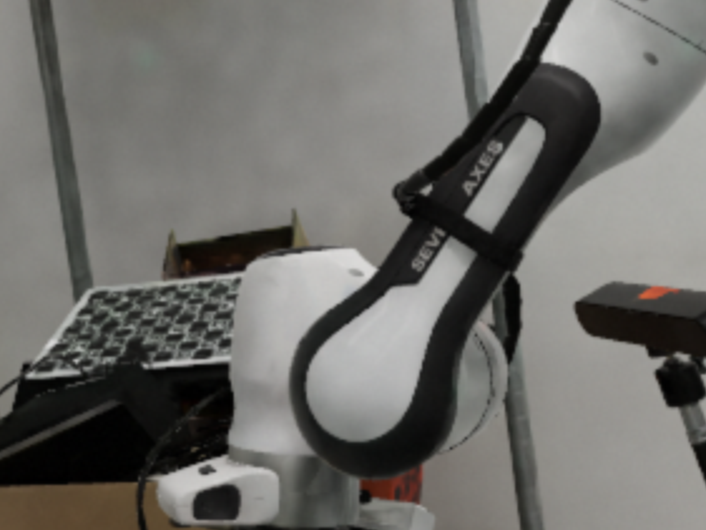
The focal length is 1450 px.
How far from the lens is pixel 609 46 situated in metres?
0.838

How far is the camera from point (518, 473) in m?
1.545

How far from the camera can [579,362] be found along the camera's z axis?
1.602m

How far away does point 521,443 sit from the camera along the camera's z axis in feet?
5.040

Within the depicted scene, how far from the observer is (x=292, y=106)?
64.89 inches

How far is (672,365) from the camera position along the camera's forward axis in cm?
99.4

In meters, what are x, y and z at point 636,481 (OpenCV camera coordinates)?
(0.304, 0.231, 1.606)

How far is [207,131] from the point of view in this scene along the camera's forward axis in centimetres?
168.5

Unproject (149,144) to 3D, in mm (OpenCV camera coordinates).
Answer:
(-242, -143, 1711)

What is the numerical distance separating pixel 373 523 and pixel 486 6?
2.382ft

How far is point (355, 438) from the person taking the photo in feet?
2.691

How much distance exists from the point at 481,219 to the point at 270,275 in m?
0.174

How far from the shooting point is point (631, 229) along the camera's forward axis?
61.38 inches

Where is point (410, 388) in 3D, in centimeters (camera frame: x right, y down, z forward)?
(3.1, 6.8, 81.4)
